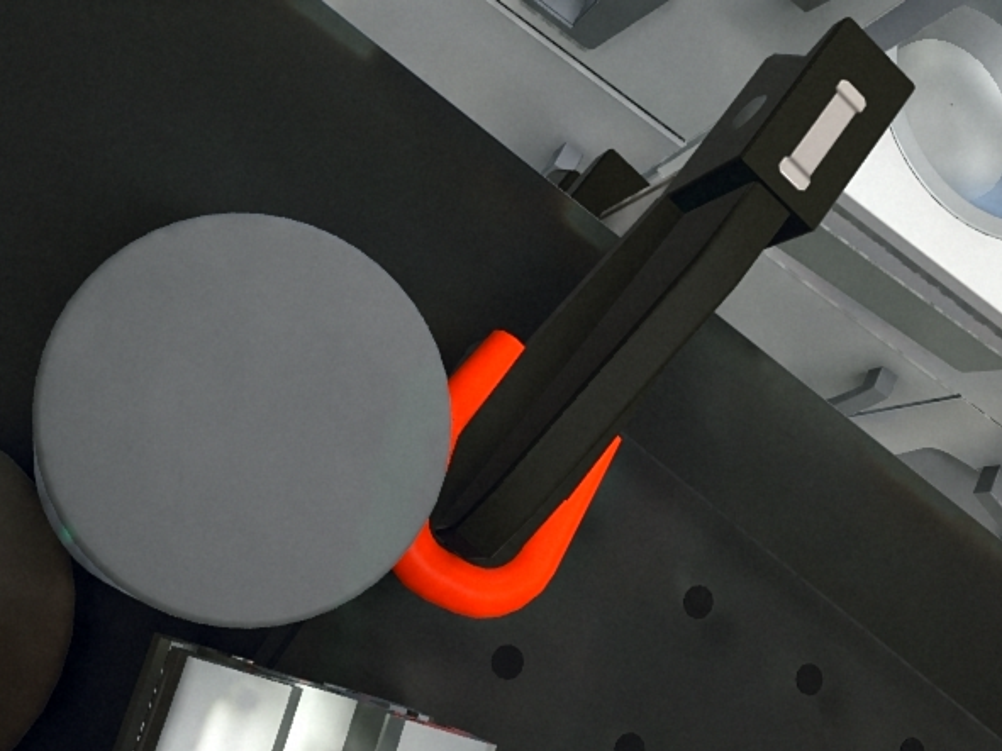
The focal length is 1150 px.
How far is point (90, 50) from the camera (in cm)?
18.3
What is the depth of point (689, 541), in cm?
19.6
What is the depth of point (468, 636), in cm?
18.1
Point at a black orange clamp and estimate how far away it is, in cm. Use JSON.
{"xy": [770, 182], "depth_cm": 16.5}
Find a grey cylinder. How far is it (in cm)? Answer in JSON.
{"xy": [258, 419], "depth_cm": 12.1}
